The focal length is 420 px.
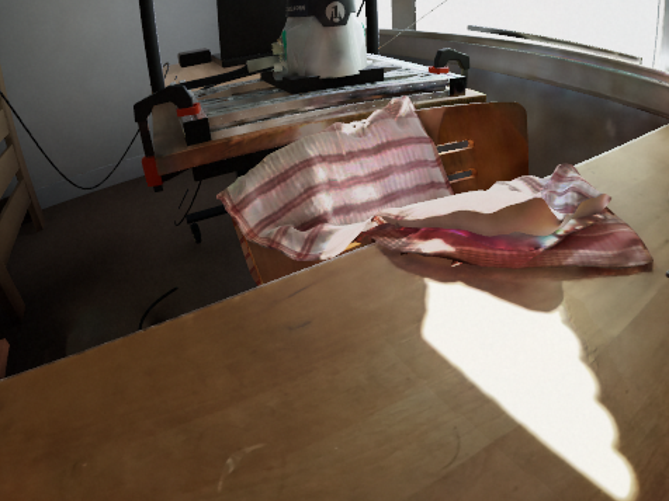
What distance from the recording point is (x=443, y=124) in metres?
0.49

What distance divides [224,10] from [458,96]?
2.637 feet

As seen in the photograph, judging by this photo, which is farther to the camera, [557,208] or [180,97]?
[180,97]

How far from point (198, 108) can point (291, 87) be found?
150mm

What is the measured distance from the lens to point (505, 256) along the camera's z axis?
11.03 inches

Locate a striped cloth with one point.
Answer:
[505,229]

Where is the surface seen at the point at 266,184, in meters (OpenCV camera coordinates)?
(-0.067, -0.064, 0.398)

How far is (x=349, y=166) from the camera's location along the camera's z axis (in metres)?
0.43

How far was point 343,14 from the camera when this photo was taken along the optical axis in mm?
592

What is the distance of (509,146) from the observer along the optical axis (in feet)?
1.71

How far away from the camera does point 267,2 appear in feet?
3.67

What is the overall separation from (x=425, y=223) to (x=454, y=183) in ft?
0.76

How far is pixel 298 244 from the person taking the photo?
380 millimetres

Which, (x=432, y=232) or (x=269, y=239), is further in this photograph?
(x=269, y=239)

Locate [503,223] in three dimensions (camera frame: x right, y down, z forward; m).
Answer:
(0.121, -0.018, 0.280)

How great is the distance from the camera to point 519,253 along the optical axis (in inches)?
11.08

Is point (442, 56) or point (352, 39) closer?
point (352, 39)

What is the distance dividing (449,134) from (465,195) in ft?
0.69
